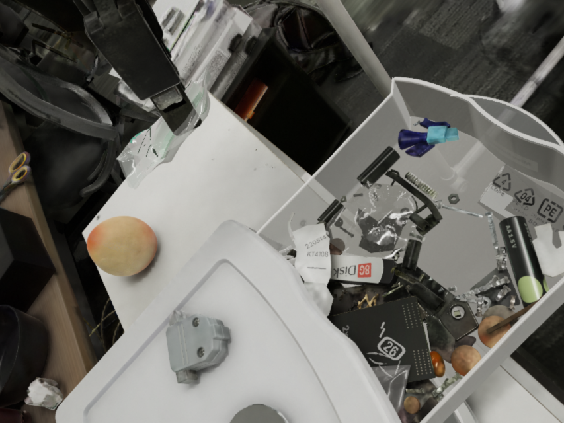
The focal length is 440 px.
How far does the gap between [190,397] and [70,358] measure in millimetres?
566

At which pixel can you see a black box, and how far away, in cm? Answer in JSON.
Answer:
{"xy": [21, 269], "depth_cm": 79.2}

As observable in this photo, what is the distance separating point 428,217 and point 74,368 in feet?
2.153

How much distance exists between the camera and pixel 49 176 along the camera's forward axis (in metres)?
1.456

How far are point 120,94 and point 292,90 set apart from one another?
472mm

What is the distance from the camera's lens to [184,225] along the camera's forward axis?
56.8 centimetres

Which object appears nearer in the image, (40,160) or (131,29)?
(131,29)

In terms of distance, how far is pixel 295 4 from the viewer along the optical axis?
150.5 centimetres

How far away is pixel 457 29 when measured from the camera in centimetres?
137.1

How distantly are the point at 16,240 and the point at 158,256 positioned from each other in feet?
1.395

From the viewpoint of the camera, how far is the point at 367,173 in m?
0.301

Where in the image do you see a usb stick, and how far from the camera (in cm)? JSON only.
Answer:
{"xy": [349, 273], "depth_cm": 28.0}

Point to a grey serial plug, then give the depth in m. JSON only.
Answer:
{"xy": [193, 342], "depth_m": 0.250}

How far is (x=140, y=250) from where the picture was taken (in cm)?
54.6

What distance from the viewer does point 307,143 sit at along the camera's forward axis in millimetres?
1401

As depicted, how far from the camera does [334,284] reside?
29.1 cm

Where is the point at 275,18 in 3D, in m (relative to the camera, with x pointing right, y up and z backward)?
(-0.022, 0.662, -1.499)

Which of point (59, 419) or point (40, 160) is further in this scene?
point (40, 160)

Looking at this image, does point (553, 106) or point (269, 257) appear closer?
point (269, 257)

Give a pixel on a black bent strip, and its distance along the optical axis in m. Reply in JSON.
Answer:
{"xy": [411, 188], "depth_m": 0.286}

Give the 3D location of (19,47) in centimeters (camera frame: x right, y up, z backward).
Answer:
(-91.7, 57.3, -155.8)
